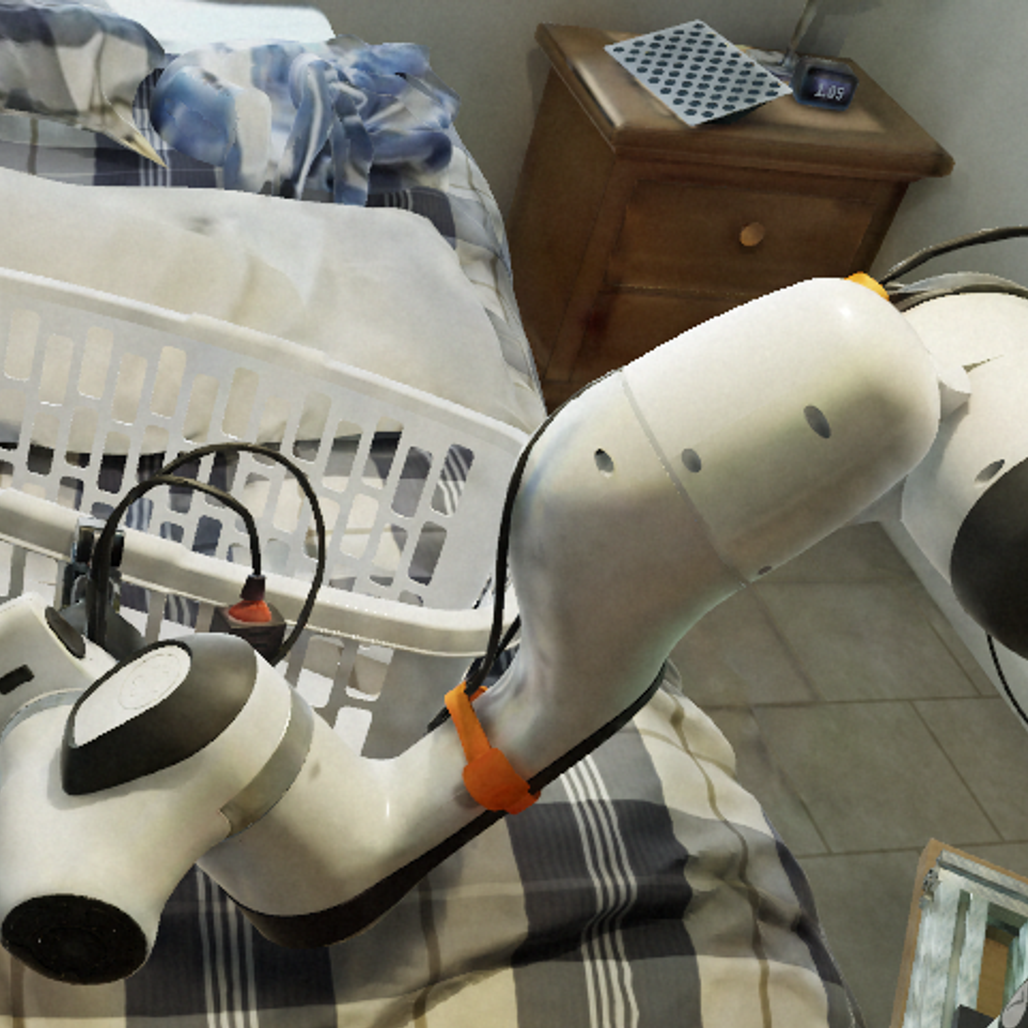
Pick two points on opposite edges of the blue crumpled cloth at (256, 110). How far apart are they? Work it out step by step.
True span ≈ 40.4 cm
Edge pixels: (151, 100), (442, 129)
Apparent span = √((442 − 151)² + (129 − 100)²) = 292 px
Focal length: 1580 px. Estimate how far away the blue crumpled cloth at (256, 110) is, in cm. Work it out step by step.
Depth = focal length × true span / apparent span = 1580 × 40.4 / 292 = 218.6 cm
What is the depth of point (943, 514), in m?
0.661
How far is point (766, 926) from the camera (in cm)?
135.9
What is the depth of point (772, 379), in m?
0.636
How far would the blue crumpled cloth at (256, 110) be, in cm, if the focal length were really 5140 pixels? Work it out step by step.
Depth = focal length × true span / apparent span = 5140 × 40.4 / 292 = 711.2 cm
